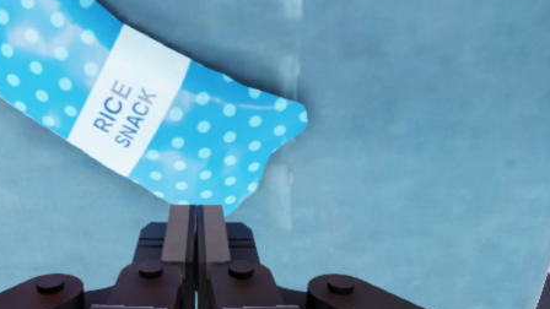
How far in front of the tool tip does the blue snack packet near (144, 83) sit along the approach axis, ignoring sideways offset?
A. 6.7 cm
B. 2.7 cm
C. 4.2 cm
A
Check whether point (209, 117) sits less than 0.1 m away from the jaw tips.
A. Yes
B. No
A
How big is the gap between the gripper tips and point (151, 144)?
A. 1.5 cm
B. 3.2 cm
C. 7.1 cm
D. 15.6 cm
C
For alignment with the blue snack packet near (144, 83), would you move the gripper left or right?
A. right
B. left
B
